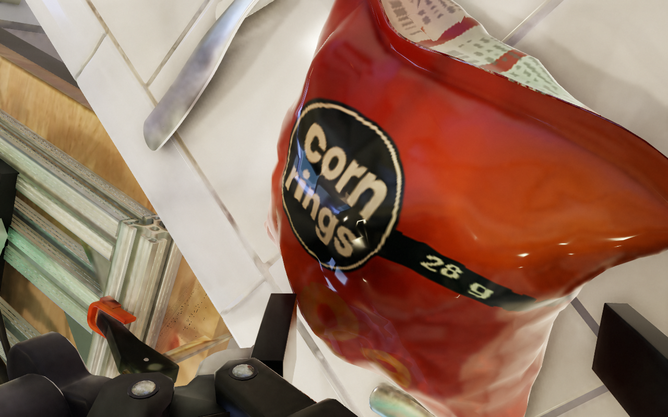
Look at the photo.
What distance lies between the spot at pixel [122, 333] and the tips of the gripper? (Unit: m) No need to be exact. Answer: The distance separating the spot at pixel [122, 333] from the fingertips is 0.32 metres.
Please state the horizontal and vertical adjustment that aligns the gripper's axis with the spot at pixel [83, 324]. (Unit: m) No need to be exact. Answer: To center the spot at pixel [83, 324] on the tool axis, the gripper moves 0.25 metres to the left and 0.15 metres down.
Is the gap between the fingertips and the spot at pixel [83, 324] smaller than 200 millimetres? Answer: No
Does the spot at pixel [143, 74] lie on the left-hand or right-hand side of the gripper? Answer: To center on the spot at pixel [143, 74], the arm must translate left.
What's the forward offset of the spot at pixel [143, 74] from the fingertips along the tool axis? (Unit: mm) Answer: The fingertips would come level with the spot at pixel [143, 74] after a forward move of 131 millimetres.
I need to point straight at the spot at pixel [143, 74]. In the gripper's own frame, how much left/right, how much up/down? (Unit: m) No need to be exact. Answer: The sideways and vertical offset from the gripper's axis to the spot at pixel [143, 74] is 0.13 metres to the left and 0.06 metres up.
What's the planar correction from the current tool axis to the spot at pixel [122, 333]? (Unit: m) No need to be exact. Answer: Aligning the claw with the spot at pixel [122, 333] in the end effector's frame takes 0.20 metres to the left and 0.13 metres down.
